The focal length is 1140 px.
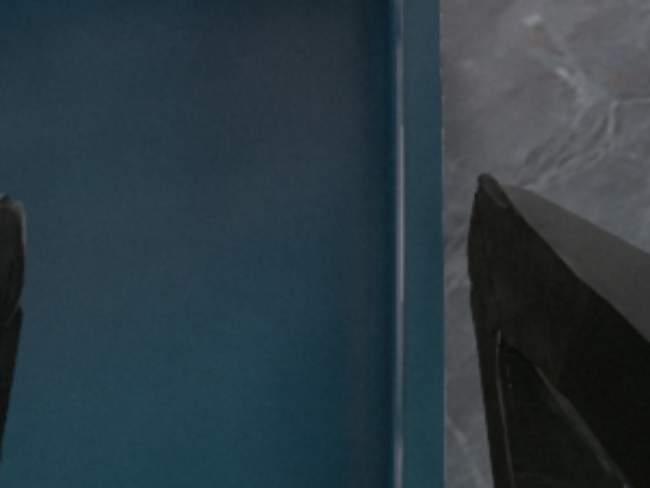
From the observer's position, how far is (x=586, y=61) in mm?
235

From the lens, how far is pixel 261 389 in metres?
0.227

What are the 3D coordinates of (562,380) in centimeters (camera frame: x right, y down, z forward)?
(1.6, 0.9, 7.8)

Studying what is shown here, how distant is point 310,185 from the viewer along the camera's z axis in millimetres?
235

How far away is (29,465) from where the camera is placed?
231 millimetres

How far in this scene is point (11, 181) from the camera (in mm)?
246

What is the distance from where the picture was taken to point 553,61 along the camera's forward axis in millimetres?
236

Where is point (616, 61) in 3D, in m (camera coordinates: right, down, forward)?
(0.060, -0.037, 0.234)

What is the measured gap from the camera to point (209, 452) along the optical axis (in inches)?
8.89

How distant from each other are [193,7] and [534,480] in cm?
17.5

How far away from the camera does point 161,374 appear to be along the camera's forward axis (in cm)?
23.1

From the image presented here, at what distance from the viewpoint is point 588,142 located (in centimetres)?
23.1

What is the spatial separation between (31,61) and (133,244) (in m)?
0.051

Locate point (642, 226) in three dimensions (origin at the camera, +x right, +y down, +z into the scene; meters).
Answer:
(0.062, -0.004, 0.226)
